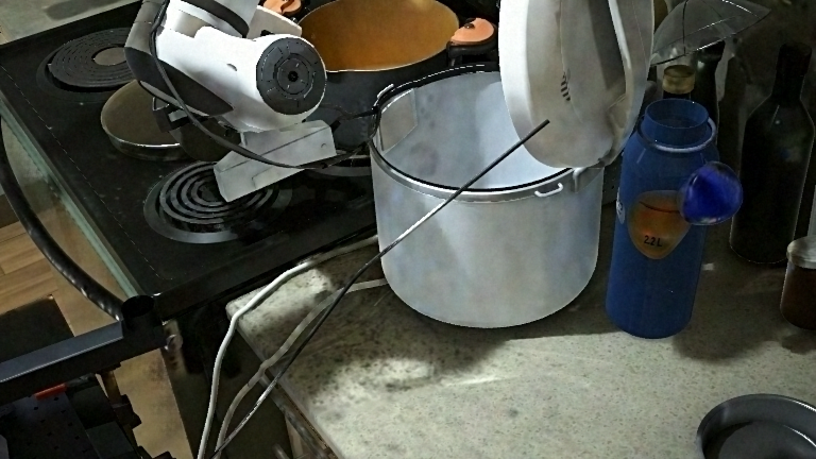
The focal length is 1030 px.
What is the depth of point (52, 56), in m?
1.687
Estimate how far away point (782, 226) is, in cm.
119.6
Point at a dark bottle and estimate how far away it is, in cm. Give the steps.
Position in the image: (784, 136)
Opposite edges: (742, 145), (809, 158)
Size in pixels = √((809 − 742)² + (158 − 145)²) = 68 px
True size ≈ 7.2 cm
Distance from the camera = focal length × true size ÷ size in pixels = 1030 × 7.2 ÷ 68 = 109.1 cm
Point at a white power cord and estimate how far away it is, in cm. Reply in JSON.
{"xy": [337, 252], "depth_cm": 130.0}
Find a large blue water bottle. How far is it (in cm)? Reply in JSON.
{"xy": [648, 278], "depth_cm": 108.8}
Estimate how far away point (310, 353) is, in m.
1.171
